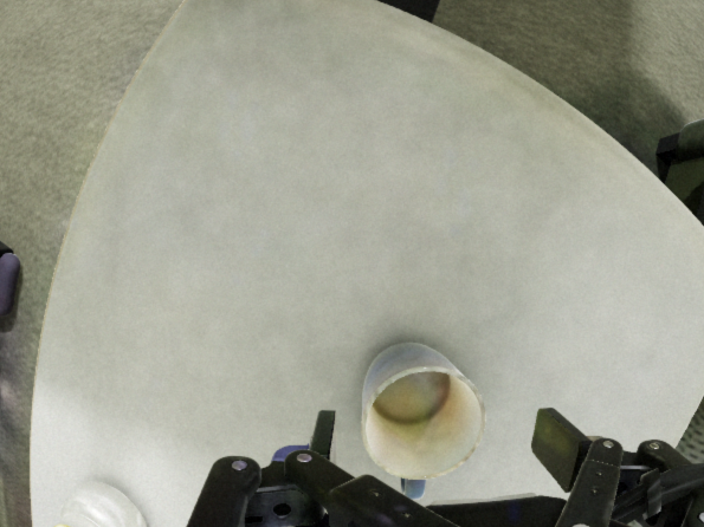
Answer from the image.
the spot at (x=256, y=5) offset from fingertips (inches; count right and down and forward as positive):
[-4.2, -10.1, 3.0]
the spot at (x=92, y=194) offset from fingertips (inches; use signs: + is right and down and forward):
[-8.9, -4.9, 3.0]
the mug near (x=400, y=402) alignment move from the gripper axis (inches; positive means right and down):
[-0.3, 0.8]
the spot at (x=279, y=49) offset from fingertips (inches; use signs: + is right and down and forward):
[-3.4, -8.4, 3.0]
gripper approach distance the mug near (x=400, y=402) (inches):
2.7
